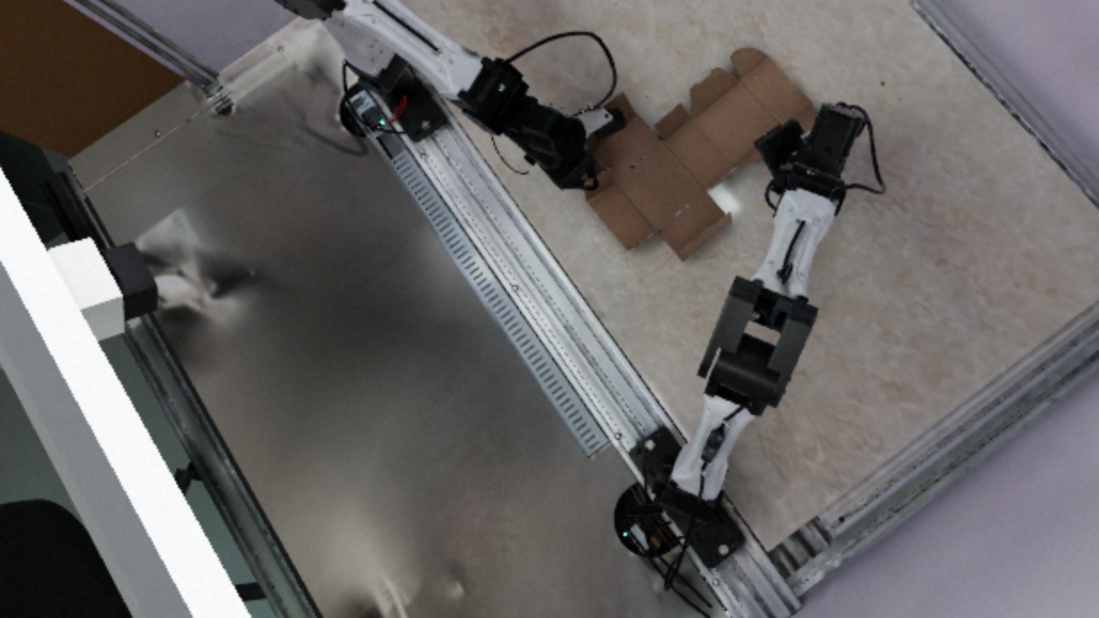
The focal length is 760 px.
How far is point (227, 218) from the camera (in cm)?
126.0
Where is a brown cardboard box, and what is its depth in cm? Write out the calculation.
Pixel: (647, 209)
Opposite edges: (602, 218), (781, 69)
Size in the image = sqrt((781 - 602)**2 + (218 - 69)**2) = 233 px
Physical size ~ 37.3 cm
Distance from the camera = focal length * physical size / size in the image = 760 * 37.3 / 233 = 121.7 cm
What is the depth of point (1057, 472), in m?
0.898
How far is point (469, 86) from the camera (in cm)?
95.6
